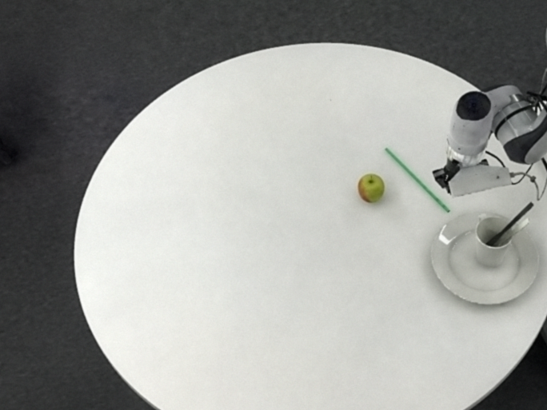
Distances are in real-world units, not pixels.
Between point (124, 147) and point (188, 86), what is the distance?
10.13 inches

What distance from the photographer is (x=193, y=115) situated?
2.570 m

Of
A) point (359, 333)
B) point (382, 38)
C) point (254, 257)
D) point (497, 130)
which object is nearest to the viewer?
point (497, 130)

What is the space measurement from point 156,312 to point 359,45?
974mm

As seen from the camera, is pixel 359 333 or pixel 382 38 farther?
pixel 382 38

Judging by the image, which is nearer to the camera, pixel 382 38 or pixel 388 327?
pixel 388 327

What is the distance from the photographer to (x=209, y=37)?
12.312 feet

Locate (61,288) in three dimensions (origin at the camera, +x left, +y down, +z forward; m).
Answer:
(0.683, 0.266, 3.159)

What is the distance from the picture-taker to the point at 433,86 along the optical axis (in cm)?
256.5

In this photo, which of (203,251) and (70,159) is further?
(70,159)

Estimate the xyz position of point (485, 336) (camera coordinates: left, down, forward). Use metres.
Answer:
(-0.480, 0.299, 2.129)

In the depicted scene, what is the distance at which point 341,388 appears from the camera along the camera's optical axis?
2090mm

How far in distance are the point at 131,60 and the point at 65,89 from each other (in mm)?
272

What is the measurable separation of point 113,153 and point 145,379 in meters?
0.654

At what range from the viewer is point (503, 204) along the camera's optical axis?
2327mm

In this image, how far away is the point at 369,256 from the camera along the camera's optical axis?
227.3 centimetres

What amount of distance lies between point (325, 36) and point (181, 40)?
0.570 m

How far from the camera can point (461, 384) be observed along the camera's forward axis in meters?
2.070

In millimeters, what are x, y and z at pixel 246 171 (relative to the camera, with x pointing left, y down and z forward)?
(68, -87, 2449)

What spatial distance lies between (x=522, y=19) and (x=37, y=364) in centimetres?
221.9

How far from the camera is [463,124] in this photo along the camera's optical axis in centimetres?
188.8

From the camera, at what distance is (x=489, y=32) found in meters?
3.661

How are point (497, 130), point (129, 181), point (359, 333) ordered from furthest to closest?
point (129, 181) → point (359, 333) → point (497, 130)
